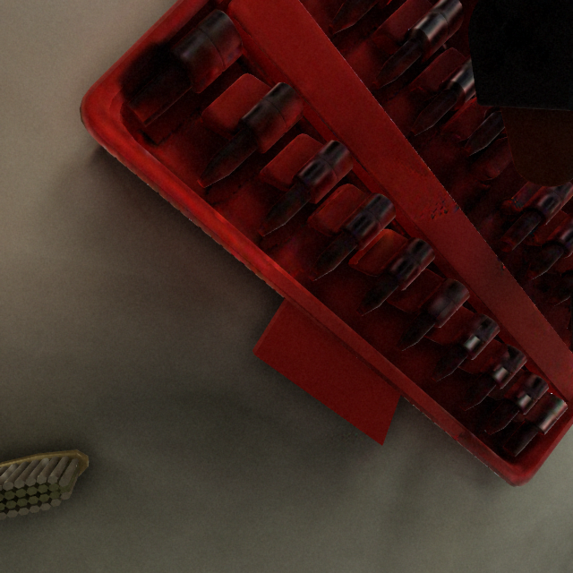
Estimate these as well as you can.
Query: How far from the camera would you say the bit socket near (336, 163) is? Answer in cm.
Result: 10 cm
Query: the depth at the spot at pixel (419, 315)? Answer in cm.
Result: 13 cm
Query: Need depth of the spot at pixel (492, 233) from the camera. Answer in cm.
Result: 14 cm
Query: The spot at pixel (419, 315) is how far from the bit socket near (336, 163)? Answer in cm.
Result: 7 cm
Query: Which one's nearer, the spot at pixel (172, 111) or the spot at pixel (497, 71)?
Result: the spot at pixel (497, 71)
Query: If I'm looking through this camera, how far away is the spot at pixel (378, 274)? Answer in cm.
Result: 12 cm
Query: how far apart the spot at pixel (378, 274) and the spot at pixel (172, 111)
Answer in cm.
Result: 9 cm
